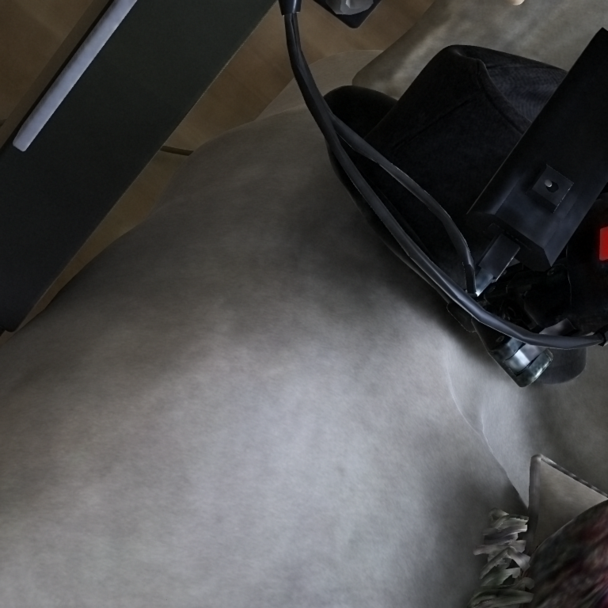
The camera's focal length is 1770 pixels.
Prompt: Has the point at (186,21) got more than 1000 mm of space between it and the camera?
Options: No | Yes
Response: No

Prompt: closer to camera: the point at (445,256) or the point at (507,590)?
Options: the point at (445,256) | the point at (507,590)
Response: the point at (507,590)

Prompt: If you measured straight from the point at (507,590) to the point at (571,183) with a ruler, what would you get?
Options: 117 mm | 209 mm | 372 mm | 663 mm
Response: 209 mm

